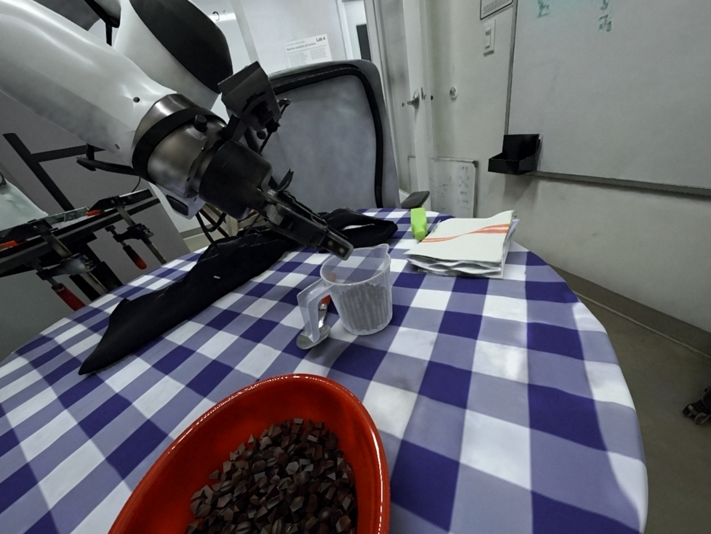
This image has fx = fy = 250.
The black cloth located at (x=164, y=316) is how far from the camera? 442 millimeters.
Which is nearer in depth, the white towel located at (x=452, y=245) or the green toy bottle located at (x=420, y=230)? The white towel is nearer.
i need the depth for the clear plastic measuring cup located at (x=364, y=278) Around 350 millimeters.
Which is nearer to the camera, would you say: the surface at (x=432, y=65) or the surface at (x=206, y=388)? I'd say the surface at (x=206, y=388).
